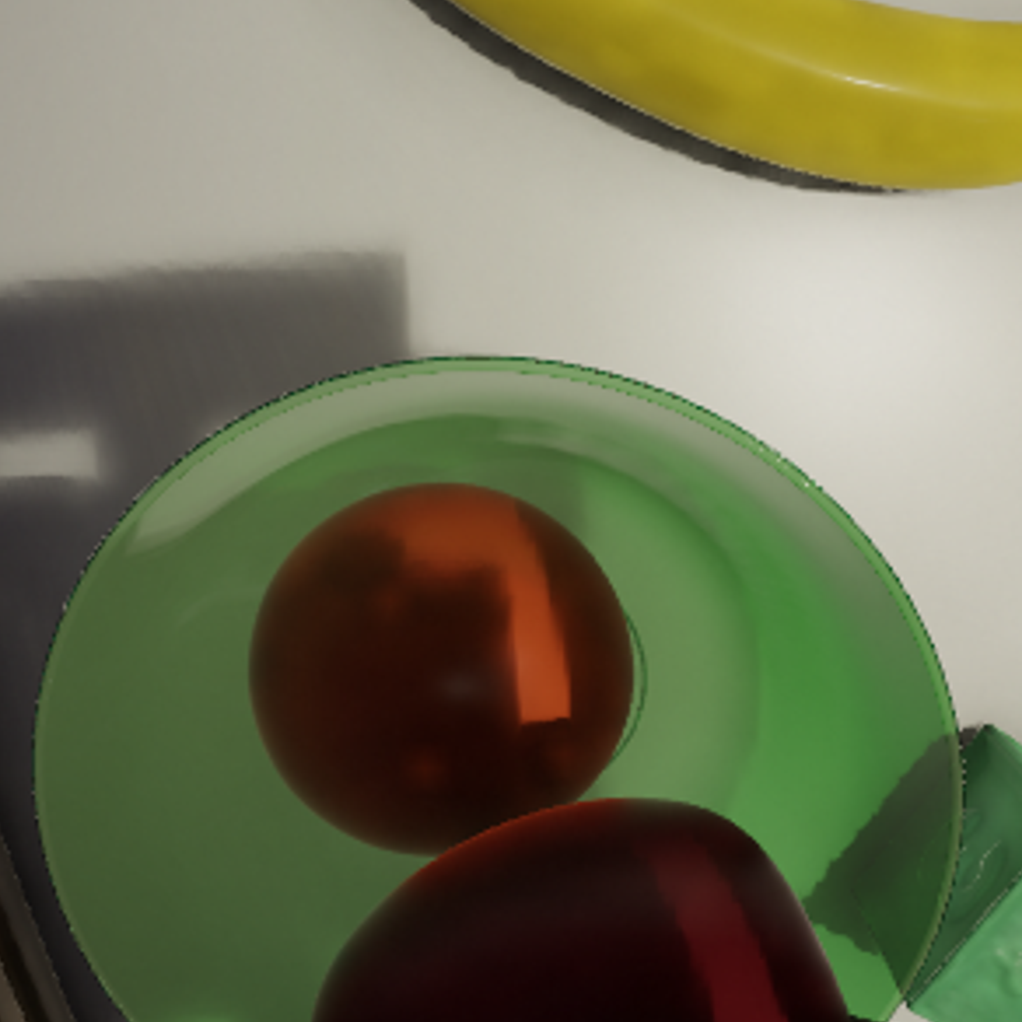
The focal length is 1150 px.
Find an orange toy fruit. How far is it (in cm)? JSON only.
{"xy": [428, 708], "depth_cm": 18.1}
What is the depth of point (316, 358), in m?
0.241
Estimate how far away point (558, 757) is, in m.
0.192
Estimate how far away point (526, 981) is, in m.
0.122
